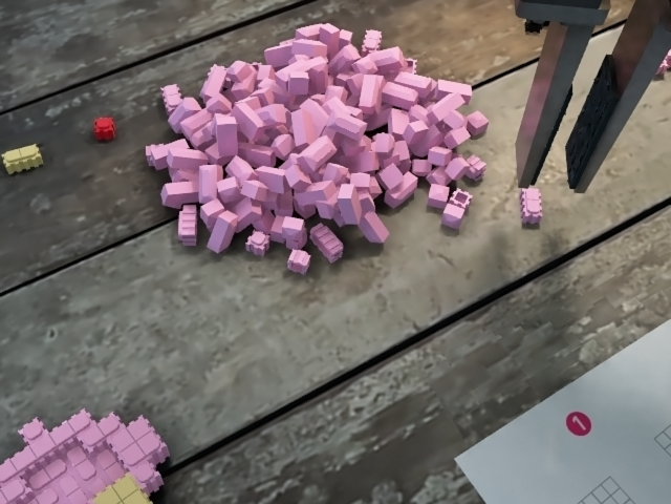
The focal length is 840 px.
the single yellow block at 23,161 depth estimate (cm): 36
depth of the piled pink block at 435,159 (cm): 36
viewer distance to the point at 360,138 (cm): 35
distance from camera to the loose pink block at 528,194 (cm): 36
